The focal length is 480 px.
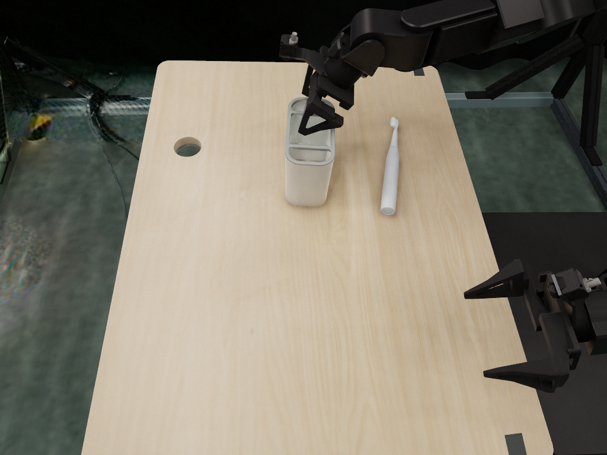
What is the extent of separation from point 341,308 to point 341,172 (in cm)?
27.0

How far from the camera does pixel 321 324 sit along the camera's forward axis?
27.89 inches

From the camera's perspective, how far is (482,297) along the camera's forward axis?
2.057 ft

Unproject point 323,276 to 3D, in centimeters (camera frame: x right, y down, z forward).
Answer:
(3.1, 7.7, 75.3)

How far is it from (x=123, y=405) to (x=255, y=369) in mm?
176

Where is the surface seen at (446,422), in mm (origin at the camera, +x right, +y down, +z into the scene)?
(189, 258, 640)

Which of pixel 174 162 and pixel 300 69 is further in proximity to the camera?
pixel 300 69

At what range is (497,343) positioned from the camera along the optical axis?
2.319 feet

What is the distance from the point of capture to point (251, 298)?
726 millimetres

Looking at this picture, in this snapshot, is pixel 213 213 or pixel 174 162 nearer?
pixel 213 213

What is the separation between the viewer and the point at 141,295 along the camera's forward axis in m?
0.720

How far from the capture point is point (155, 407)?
632mm

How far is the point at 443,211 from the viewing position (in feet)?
2.751

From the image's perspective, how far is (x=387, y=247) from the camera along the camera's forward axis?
0.791 meters

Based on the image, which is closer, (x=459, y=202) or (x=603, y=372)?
(x=459, y=202)

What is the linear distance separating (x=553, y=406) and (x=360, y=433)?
61.9 cm

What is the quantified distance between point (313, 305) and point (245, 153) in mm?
328

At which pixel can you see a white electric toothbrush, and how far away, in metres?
(387, 199), 0.816 metres
